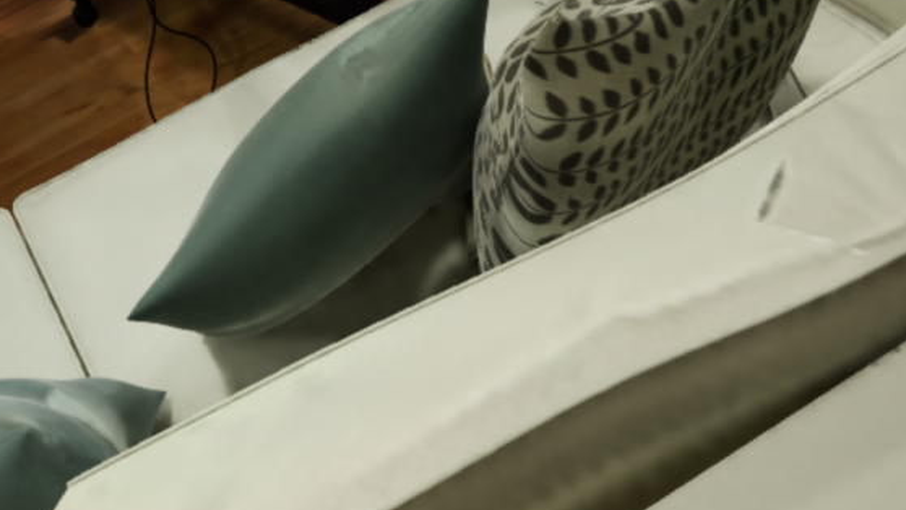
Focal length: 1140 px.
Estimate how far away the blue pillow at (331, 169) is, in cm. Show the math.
Real size ≈ 35.6 cm
Endpoints: (130, 319), (483, 57)
Size in pixels = sqrt((483 - 130)^2 + (319 - 57)^2) = 440 px
Distance from the camera = focal length * real size / size in pixels = 1140 * 35.6 / 440 = 92.2 cm
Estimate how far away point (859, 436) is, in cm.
61.6
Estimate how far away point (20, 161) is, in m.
2.25
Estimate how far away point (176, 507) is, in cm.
60.4
